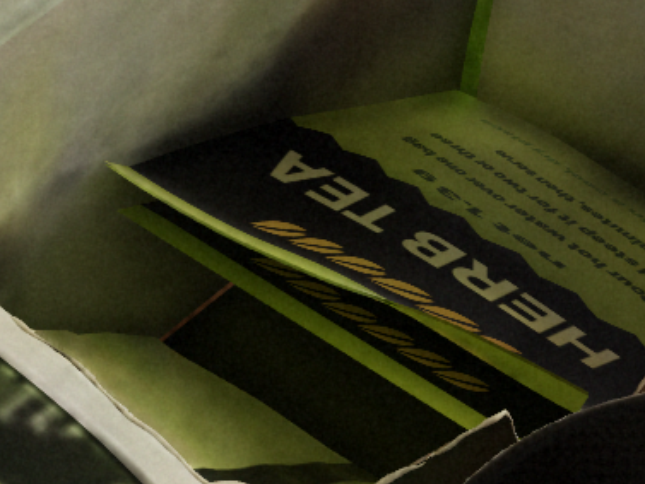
depth of the tea sachet located at (x=606, y=306) - 21.5 inches
measured depth of the spot at pixel (x=404, y=233) - 21.5 inches
nearer the camera, the spot at pixel (x=187, y=60) or the spot at pixel (x=100, y=455) - the spot at pixel (x=100, y=455)
the spot at pixel (x=156, y=320) depth (from camera) - 22.7 inches
camera-to-spot at pixel (x=124, y=98) distance - 21.1 inches
